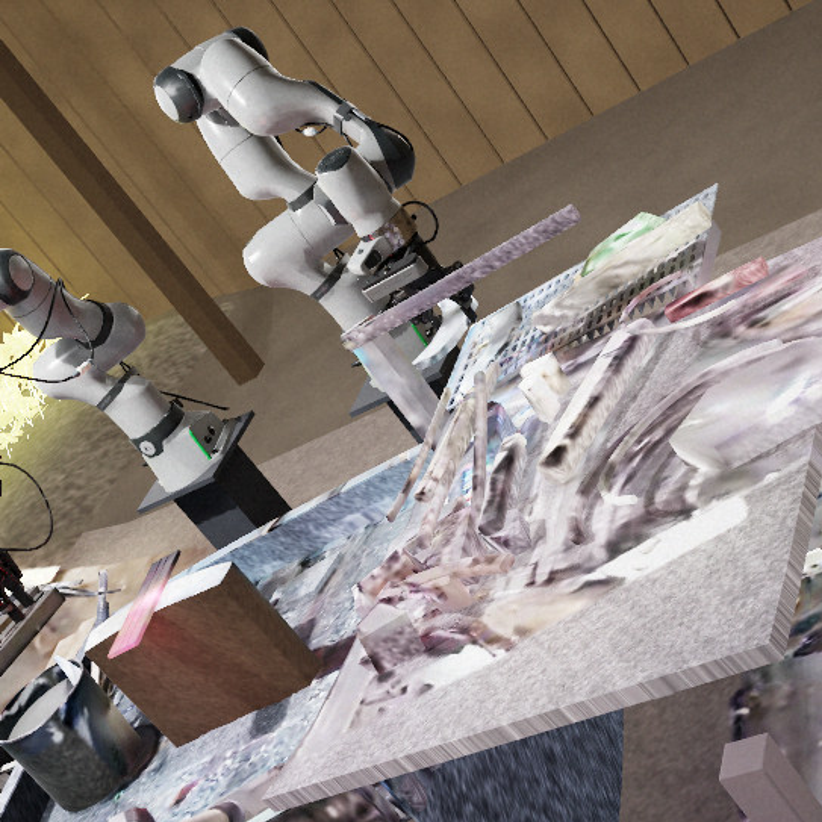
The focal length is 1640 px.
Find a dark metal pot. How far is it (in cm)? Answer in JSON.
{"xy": [46, 731], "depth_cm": 281.7}
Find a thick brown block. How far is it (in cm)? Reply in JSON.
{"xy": [206, 674], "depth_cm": 277.6}
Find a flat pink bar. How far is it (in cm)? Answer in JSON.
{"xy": [159, 579], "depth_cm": 279.0}
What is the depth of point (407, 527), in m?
2.361
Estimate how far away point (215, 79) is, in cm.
280.2
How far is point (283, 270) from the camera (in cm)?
300.7
